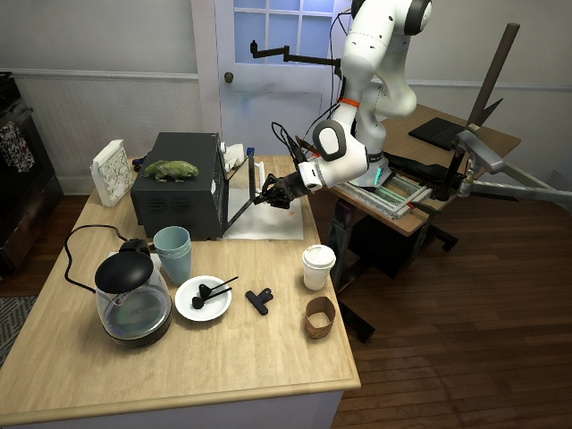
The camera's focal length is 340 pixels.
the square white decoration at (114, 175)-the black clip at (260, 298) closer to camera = The black clip.
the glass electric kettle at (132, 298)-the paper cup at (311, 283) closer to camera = The glass electric kettle.
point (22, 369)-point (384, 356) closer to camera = Point (22, 369).
